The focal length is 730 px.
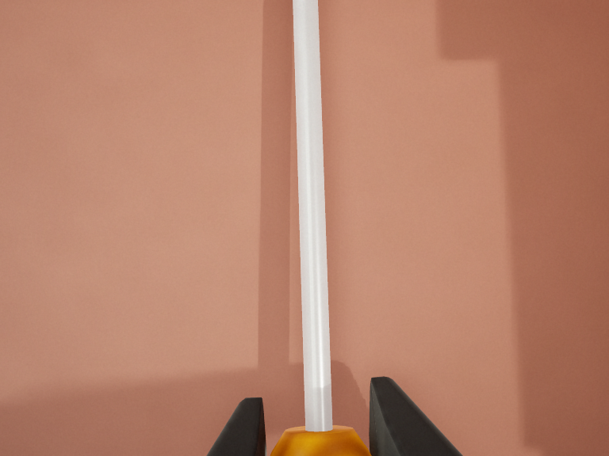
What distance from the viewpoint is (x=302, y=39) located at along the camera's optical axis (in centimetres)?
11.3

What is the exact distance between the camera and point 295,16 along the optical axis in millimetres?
114

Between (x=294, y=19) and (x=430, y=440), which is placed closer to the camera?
(x=430, y=440)

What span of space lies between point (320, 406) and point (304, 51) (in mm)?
53

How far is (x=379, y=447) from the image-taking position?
0.325ft

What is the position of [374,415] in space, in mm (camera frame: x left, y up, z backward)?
(-10, -27, -104)

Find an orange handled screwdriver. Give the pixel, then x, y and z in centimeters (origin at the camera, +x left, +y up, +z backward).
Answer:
(340, 441), at (-0.5, -3.0, -10.1)

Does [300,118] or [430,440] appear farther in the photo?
[300,118]

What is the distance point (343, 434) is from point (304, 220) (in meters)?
0.031

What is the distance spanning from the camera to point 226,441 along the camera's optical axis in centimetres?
9.3

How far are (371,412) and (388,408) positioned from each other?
0.56 inches

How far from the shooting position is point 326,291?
10.8cm

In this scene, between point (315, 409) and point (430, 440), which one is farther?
point (315, 409)

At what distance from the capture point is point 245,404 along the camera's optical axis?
0.106 m

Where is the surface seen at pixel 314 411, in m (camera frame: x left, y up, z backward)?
(-0.001, -0.026, -0.105)

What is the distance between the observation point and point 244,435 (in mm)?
95

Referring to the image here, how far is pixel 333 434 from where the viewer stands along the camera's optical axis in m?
0.102
